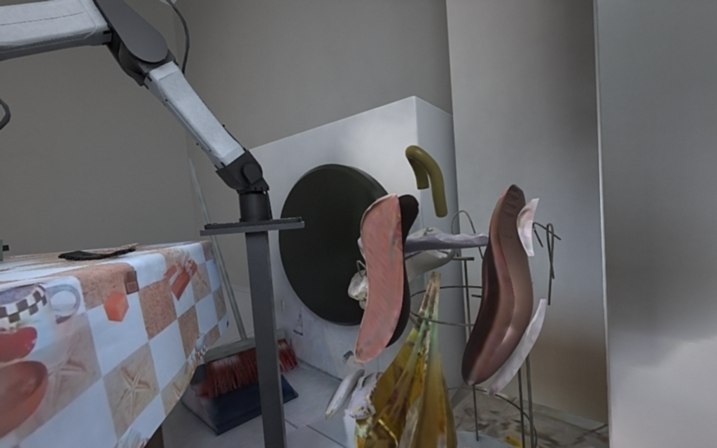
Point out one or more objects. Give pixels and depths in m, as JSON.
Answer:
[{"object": "black scalloped snap clip", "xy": [75, 255], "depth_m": 0.351}, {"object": "slipper", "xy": [389, 277], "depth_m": 0.361}, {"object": "pale purple cloth", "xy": [448, 242], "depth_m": 0.447}, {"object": "wire rack", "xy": [531, 418], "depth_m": 0.505}, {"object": "broom", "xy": [231, 353], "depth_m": 1.043}]

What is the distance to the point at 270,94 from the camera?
212.6 centimetres

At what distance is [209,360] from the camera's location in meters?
1.004

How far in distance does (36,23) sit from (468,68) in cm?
92.2

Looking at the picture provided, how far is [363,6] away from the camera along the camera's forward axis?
1591 millimetres

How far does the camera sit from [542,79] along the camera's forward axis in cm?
77.3

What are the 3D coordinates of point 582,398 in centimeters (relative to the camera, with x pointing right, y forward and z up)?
(58.1, 77.9, -45.2)

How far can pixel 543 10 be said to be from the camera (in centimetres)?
75.9

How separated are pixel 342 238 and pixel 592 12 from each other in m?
0.817

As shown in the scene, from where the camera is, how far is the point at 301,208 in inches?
38.16

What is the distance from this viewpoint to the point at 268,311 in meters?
0.664

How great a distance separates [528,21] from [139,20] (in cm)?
87.3

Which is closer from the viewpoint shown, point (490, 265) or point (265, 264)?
point (490, 265)

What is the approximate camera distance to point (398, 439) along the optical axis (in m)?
0.478

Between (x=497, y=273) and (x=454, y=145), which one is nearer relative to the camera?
(x=497, y=273)

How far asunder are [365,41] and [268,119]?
0.916 meters

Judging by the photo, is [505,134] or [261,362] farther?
[505,134]

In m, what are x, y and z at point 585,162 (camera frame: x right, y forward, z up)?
(0.554, 0.733, 0.149)
